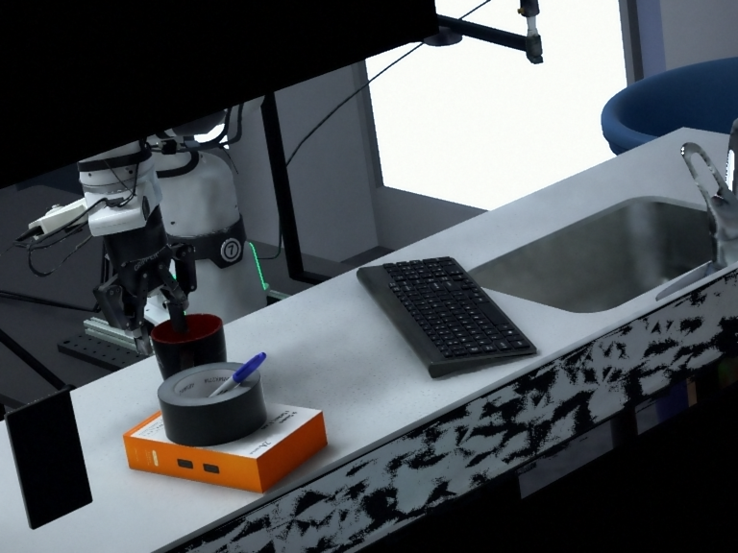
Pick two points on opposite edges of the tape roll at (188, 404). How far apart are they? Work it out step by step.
Actual span ≈ 11.4 cm
Opposite edges: (161, 414), (263, 394)
Apparent span = sqrt((263 - 161)^2 + (414 - 394)^2) = 104 px
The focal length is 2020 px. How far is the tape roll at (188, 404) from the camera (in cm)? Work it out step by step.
Distance = focal length * actual span / apparent span = 2020 * 11.4 / 104 = 221.4 cm
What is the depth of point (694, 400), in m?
3.247
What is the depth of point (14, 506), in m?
2.248
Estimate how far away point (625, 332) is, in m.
2.229
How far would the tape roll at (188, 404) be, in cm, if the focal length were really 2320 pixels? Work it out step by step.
Distance = focal length * actual span / apparent span = 2320 * 11.4 / 104 = 254.3 cm
